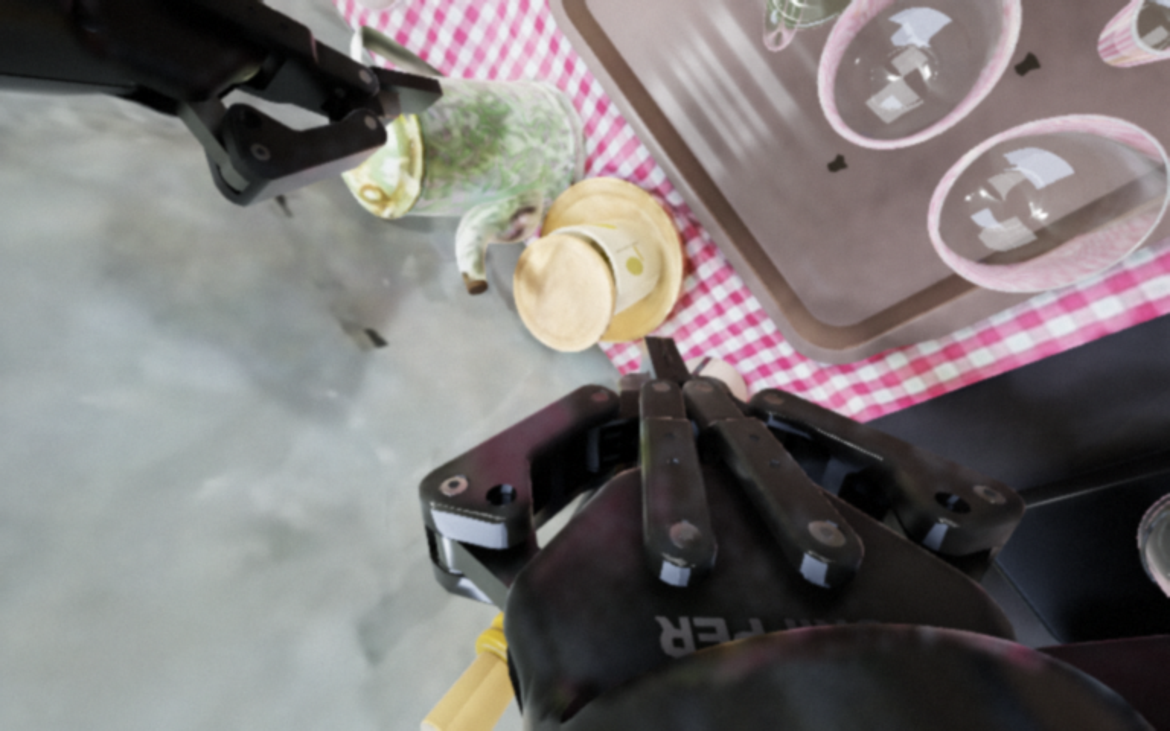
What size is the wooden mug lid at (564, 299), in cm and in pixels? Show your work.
True size ~ 9.8 cm
Endpoints: (564, 234), (564, 351)
Size in pixels = 351 - 234 = 117 px
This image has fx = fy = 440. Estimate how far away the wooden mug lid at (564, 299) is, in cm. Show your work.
Depth = focal length * true size / size in pixels = 440 * 9.8 / 117 = 36.9 cm
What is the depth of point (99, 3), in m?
0.117
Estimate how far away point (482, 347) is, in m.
0.388
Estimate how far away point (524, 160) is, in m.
0.371
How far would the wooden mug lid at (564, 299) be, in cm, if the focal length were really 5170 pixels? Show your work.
Depth = focal length * true size / size in pixels = 5170 * 9.8 / 117 = 433.0 cm
